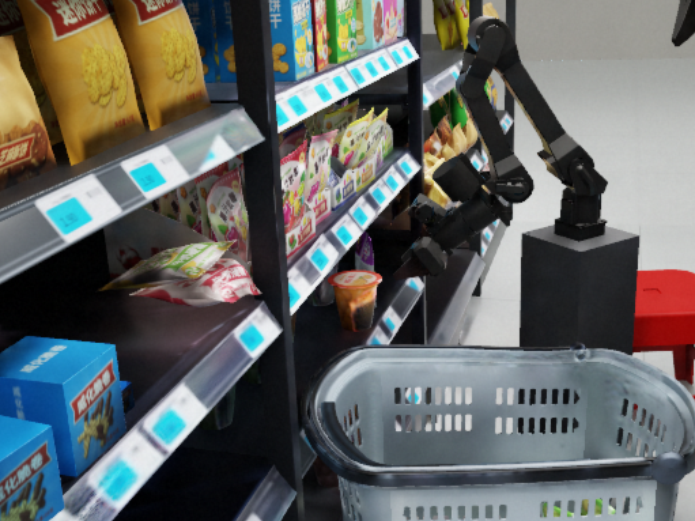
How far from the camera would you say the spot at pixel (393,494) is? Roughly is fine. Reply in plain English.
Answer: Around 1.1 meters.
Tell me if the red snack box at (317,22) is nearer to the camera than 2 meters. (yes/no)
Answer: Yes
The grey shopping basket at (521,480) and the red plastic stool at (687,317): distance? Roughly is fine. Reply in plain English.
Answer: Around 0.9 meters, point to point.
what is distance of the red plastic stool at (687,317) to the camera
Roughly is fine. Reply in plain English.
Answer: 1.8 meters or so.
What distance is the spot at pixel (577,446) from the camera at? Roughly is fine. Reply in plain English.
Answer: 1.4 meters.
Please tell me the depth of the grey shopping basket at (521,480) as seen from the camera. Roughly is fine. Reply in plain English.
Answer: The camera is 1.0 meters from the grey shopping basket at (521,480).
